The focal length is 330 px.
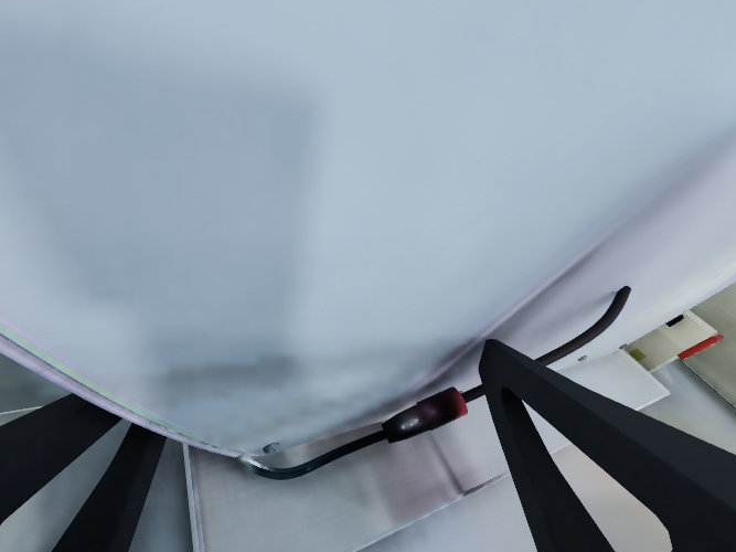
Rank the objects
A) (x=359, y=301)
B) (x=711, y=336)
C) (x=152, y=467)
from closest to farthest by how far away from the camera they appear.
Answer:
(x=359, y=301), (x=152, y=467), (x=711, y=336)

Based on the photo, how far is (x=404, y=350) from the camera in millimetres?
95

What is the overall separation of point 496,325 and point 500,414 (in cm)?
2.6

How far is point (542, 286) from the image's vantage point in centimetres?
10.2

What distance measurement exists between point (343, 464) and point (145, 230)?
0.113m

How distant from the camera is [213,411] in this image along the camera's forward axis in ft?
0.242

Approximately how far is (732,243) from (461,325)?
14.1cm

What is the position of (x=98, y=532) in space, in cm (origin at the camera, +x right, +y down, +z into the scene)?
(-6.5, 6.1, 7.3)

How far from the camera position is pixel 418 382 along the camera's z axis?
0.121 metres

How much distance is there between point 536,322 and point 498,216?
0.075m

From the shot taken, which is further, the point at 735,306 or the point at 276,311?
the point at 735,306

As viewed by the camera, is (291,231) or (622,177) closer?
(291,231)

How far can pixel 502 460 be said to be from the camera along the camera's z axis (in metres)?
0.152

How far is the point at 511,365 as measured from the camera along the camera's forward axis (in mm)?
98

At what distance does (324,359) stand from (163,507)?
85 millimetres

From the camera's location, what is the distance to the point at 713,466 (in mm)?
58

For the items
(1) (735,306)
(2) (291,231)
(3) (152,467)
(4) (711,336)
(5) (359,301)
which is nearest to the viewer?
(2) (291,231)

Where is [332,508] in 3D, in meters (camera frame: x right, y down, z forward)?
(-0.013, 0.076, 0.110)

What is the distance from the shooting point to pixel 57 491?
0.313 feet

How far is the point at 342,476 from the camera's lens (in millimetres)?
118

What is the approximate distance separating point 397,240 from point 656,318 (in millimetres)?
232

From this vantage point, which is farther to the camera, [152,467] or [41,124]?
[152,467]

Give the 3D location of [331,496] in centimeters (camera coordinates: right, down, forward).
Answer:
(-1.4, 7.3, 11.2)
